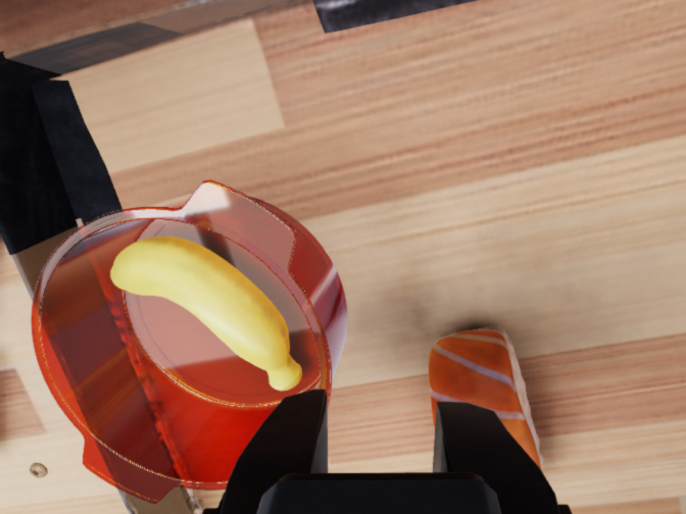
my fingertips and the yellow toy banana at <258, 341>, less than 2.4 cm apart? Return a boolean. False
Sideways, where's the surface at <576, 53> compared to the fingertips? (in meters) 0.050 to the right
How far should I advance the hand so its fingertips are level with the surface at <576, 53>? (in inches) 1.8
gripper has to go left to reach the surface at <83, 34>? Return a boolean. True
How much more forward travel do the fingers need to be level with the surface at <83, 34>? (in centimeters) 4.0
